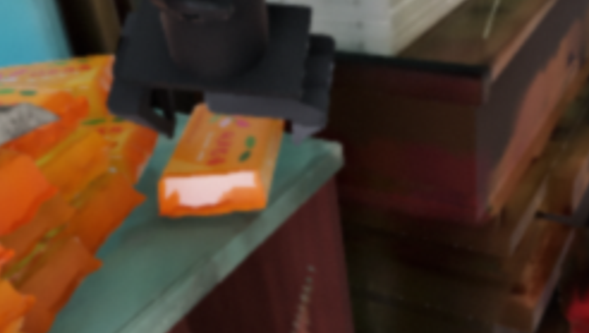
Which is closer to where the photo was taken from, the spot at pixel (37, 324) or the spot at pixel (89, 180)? the spot at pixel (37, 324)
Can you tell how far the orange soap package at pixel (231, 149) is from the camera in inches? 18.2 in
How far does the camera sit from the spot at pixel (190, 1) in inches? 13.3 in
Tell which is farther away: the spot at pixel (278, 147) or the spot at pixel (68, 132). the spot at pixel (278, 147)
